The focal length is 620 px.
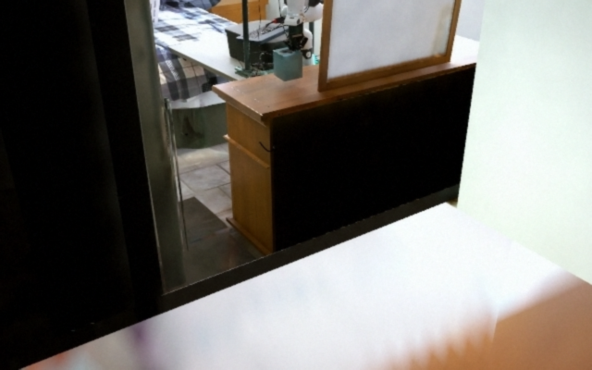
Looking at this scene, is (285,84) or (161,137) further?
(285,84)

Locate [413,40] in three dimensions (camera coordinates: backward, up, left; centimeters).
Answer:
(-331.3, 77.0, -62.7)

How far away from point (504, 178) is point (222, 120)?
2.094m

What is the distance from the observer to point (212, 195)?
13.042ft

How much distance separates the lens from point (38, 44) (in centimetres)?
218.7

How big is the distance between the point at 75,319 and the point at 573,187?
2.432 m

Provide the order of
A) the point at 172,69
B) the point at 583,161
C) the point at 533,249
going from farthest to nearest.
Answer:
the point at 172,69 > the point at 533,249 > the point at 583,161

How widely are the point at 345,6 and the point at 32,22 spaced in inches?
56.11

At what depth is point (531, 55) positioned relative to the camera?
3080 millimetres

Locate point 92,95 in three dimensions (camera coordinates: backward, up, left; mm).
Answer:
(-2366, 339, 774)

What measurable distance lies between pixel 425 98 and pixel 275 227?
1.103m

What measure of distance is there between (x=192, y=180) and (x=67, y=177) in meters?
1.734

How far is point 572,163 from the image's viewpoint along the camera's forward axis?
3.050 metres

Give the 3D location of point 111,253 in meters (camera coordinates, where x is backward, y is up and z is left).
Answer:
(-2.689, -0.297, 0.796)

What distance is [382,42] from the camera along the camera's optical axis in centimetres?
319.4

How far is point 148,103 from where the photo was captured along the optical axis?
100.36 inches

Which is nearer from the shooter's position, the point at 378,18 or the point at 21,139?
the point at 21,139

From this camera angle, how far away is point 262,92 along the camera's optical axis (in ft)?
10.245

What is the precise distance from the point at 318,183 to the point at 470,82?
1.118 m

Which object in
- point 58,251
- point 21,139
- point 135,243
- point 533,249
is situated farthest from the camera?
point 533,249

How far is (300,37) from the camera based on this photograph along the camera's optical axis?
3104 mm

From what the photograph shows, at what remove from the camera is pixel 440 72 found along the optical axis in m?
3.411

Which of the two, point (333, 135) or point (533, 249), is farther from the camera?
point (533, 249)
